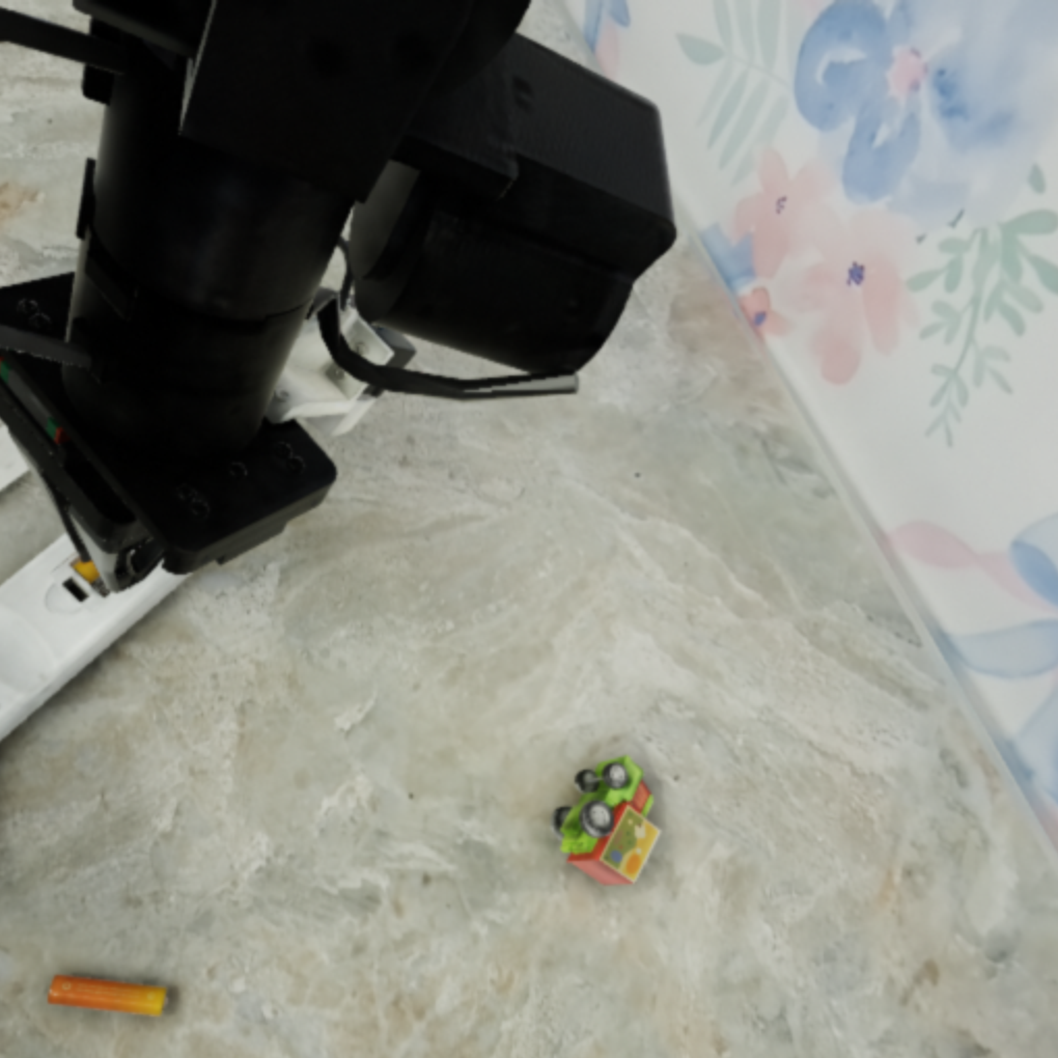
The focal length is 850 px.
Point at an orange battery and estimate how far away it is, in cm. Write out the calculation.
Location: (94, 994)
Edges: (50, 988), (167, 1002)
Size in pixels = √((167 - 50)² + (1002 - 988)²) = 118 px
Actual size ≈ 4.4 cm
Depth = focal length × actual size / size in pixels = 850 × 4.4 / 118 = 31.7 cm
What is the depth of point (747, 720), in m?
0.443
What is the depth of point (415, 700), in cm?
40.5
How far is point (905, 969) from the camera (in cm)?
41.9
